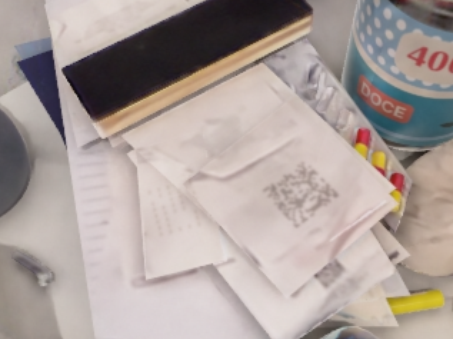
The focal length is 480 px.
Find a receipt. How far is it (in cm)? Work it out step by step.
Position in the image: (302, 219)
Endpoints: (241, 138), (341, 251)
Span in pixels = sqrt((341 - 241)**2 + (251 - 138)**2) = 151 px
Real span ~ 8.0 cm
Depth = focal length * real span / span in pixels = 480 * 8.0 / 151 = 25.4 cm
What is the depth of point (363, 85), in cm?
28.9
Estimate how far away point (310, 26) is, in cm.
28.5
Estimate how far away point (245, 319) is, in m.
0.238
